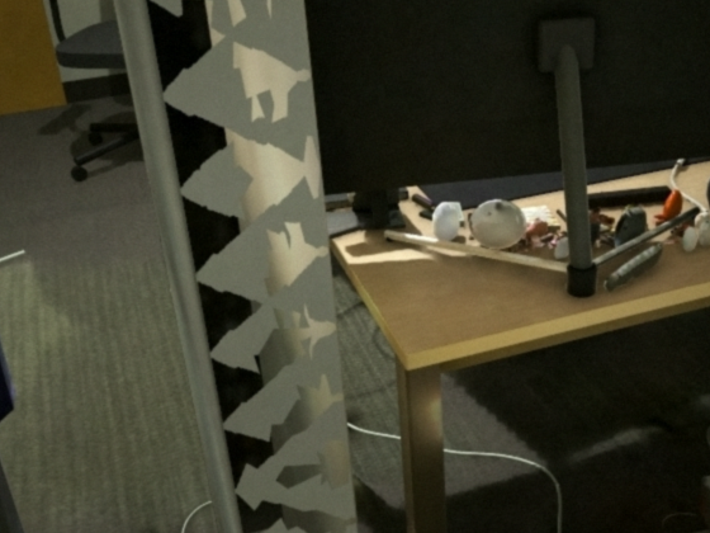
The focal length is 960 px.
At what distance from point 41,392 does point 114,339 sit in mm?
264

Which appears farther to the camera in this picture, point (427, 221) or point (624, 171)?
point (624, 171)

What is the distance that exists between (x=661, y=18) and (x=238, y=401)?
1027mm

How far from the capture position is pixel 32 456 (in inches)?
88.35

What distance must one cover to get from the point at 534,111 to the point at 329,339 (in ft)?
1.548

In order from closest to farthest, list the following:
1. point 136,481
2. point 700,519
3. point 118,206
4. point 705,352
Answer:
1. point 700,519
2. point 136,481
3. point 705,352
4. point 118,206

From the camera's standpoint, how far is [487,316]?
1209 millimetres

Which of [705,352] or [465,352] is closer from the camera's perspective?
[465,352]

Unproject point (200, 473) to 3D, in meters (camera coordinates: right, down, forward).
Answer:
(-0.339, 0.457, 2.139)

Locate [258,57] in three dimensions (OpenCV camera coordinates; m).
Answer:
(-0.111, -0.239, 1.112)

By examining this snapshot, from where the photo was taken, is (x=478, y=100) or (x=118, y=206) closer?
(x=478, y=100)

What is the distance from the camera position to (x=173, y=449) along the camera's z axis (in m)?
2.221

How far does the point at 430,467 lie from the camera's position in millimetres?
1311

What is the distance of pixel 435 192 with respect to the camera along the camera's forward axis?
1.538m

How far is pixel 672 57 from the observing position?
122.8 cm

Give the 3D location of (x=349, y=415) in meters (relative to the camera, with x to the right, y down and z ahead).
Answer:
(-0.013, 0.352, 2.276)

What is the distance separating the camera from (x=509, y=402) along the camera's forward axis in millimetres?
2267

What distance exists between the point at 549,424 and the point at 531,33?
3.923 feet

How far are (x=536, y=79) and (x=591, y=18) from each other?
105 mm

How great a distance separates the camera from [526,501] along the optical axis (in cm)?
197.3

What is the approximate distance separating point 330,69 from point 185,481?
118.0 cm

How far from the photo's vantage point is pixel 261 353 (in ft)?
5.665

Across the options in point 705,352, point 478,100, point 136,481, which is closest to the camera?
point 478,100
